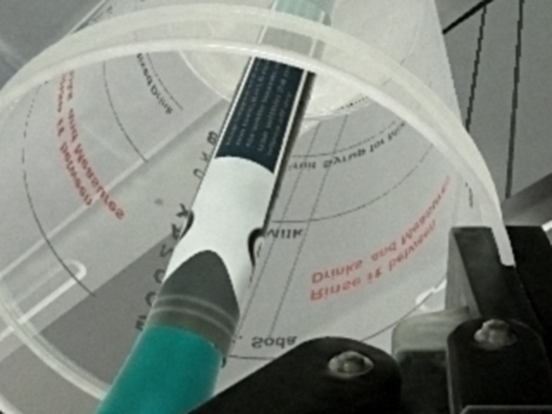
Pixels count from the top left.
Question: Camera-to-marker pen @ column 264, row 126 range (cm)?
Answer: Approximately 21.1 cm.

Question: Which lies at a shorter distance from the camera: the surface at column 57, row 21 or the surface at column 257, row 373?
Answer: The nearer one is the surface at column 257, row 373.

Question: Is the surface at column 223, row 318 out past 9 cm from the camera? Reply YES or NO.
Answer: YES

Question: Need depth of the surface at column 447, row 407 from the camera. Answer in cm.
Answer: I'd estimate 12.2 cm.

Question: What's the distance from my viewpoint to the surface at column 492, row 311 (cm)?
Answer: Close to 13.8 cm.

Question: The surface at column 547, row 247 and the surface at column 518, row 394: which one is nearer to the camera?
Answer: The surface at column 518, row 394 is closest.

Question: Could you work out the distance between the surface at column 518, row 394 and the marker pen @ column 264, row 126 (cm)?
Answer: approx 10.8 cm

